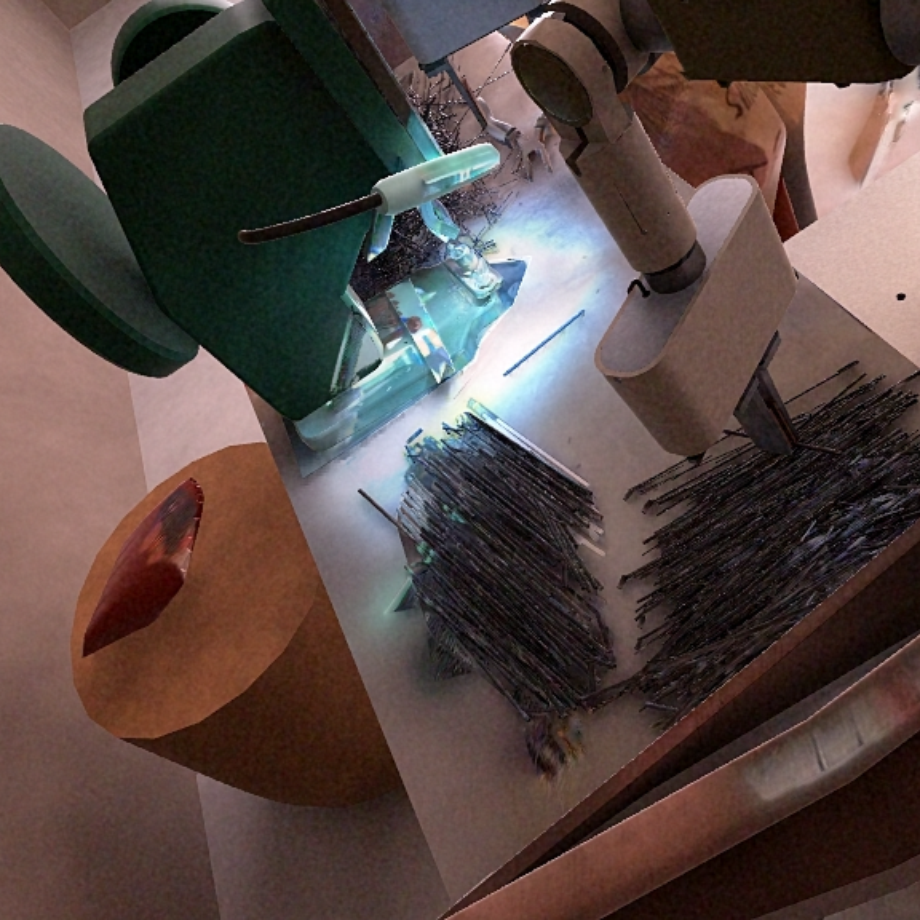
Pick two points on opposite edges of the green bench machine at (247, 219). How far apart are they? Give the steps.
Actual span: about 30.2 cm
Edges: (107, 360), (394, 74)
Apparent span = sqrt((394 - 107)^2 + (360 - 74)^2) = 405 px
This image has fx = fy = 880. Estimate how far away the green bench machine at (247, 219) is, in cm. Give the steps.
Depth = focal length * actual span / apparent span = 880 * 30.2 / 405 = 65.6 cm
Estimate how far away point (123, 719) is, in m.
1.126
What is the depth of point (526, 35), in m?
0.397
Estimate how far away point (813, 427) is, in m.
0.657
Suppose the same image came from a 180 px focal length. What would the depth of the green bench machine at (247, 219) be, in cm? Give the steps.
Depth = focal length * actual span / apparent span = 180 * 30.2 / 405 = 13.4 cm
